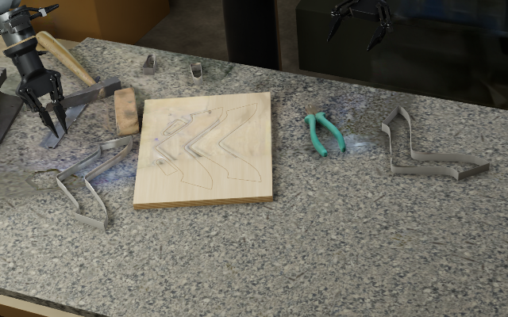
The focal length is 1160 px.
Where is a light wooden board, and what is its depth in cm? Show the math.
Pixel: (176, 167)
Opposite edges: (138, 154), (271, 146)
Size in pixels = sqrt((271 - 138)^2 + (154 - 146)^2) = 133 px
Real size ≈ 26.7 cm
Distance from the camera = focal length * real size / size in pixels = 1160 * 26.7 / 133 = 232.9 cm
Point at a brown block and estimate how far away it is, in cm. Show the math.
Pixel: (126, 114)
Opposite edges: (115, 112), (137, 110)
Size in pixels = sqrt((137 - 115)^2 + (112 - 110)^2) = 22 px
Real size ≈ 4.6 cm
Distance from the camera = focal length * real size / size in pixels = 1160 * 4.6 / 22 = 242.5 cm
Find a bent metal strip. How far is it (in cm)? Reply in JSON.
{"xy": [414, 169], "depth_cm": 224.2}
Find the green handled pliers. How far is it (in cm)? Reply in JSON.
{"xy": [340, 140], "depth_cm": 231.3}
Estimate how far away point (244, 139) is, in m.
2.344
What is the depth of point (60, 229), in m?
2.208
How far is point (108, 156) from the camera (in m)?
2.363
